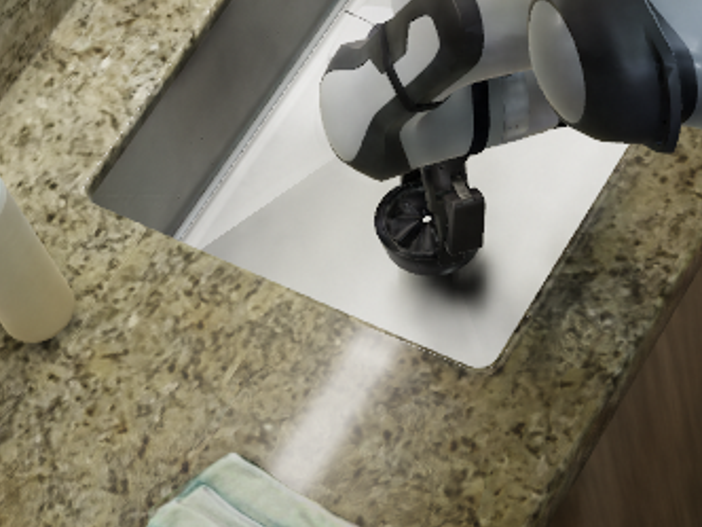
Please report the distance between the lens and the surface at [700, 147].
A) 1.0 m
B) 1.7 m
B
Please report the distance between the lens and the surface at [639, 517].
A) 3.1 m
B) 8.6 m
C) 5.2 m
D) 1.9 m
D
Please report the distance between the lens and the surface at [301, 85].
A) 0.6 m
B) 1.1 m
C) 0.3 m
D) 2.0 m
D
